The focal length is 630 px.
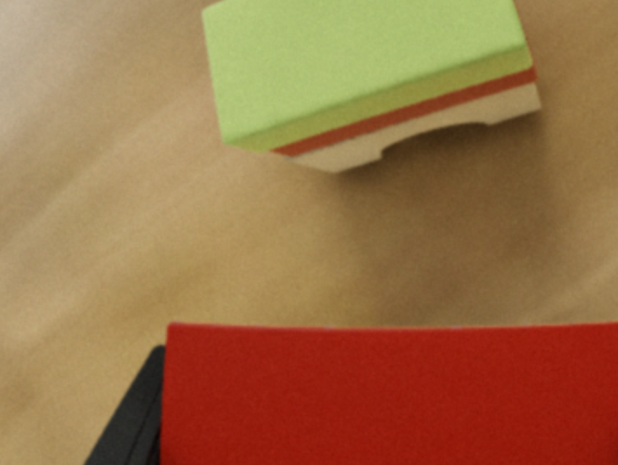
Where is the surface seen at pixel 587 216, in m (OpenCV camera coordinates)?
(0.070, -0.003, 0.146)

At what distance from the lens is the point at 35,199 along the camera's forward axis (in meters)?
0.23

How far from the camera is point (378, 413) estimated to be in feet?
0.24

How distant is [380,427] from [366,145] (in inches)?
3.43

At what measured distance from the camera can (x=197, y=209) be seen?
0.20 metres

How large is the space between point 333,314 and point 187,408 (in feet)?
0.33

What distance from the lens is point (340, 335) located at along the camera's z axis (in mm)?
78

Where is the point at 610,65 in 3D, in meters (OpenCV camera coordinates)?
(0.077, -0.043, 0.143)

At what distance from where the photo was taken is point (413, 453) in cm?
7.3

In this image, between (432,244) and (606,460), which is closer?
(606,460)

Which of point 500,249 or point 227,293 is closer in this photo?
point 500,249

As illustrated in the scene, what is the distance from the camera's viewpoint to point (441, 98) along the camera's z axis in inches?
4.77

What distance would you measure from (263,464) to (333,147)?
85 millimetres

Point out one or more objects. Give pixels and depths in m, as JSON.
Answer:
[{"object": "cream arch block", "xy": [495, 114], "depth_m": 0.145}, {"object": "green rectangular block", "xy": [392, 7], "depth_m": 0.105}]

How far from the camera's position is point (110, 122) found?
0.21 meters

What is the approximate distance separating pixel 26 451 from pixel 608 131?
9.54 inches

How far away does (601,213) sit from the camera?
14.5 centimetres
